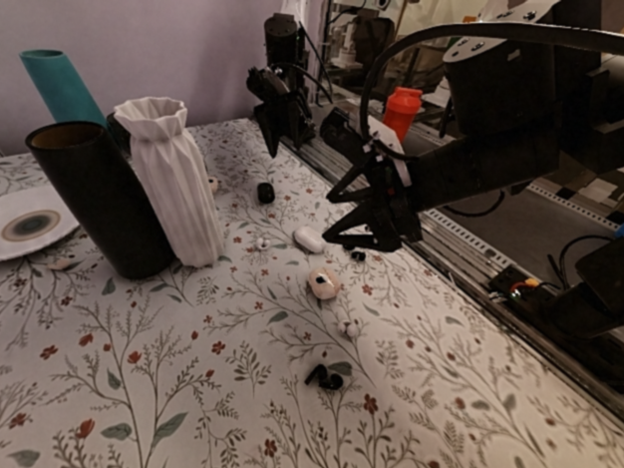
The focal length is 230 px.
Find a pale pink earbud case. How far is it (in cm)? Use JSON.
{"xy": [319, 279], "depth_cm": 37.2}
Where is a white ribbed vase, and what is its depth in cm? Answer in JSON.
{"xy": [171, 159], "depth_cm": 25.9}
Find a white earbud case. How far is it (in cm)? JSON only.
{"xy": [316, 243], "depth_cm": 42.4}
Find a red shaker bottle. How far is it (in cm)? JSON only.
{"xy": [399, 114], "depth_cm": 66.2}
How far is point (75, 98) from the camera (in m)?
0.485
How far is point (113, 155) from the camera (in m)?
0.266
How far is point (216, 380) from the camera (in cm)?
28.9
